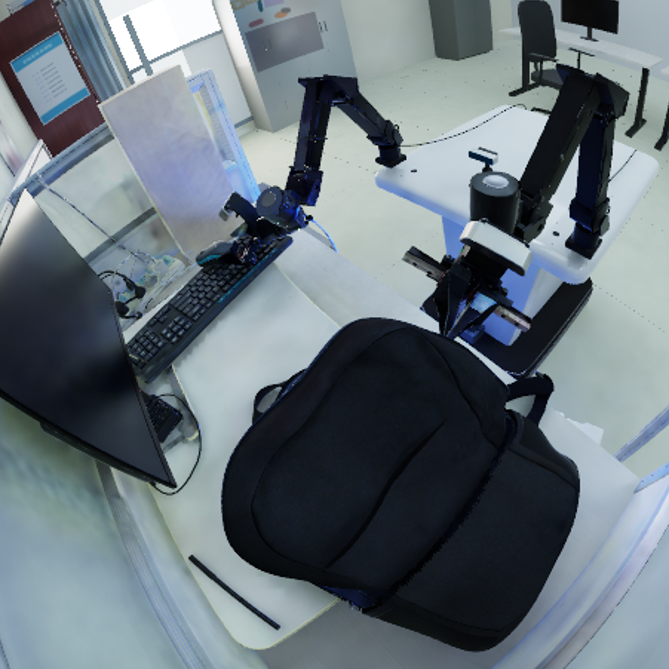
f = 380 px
(1) Check which of the black monitor at (57, 352) and the spot at pixel (525, 235) is farther from the camera.
Options: the spot at pixel (525, 235) | the black monitor at (57, 352)
Solution: the spot at pixel (525, 235)
(2) I need to know which of the spot at pixel (166, 620) and the spot at pixel (63, 131) is farther from the camera.
Options: the spot at pixel (166, 620) | the spot at pixel (63, 131)
Solution: the spot at pixel (63, 131)
(3) Of the two, the spot at pixel (337, 567) and the spot at pixel (576, 212), which is closest to the camera?
Options: the spot at pixel (337, 567) | the spot at pixel (576, 212)
Solution: the spot at pixel (337, 567)
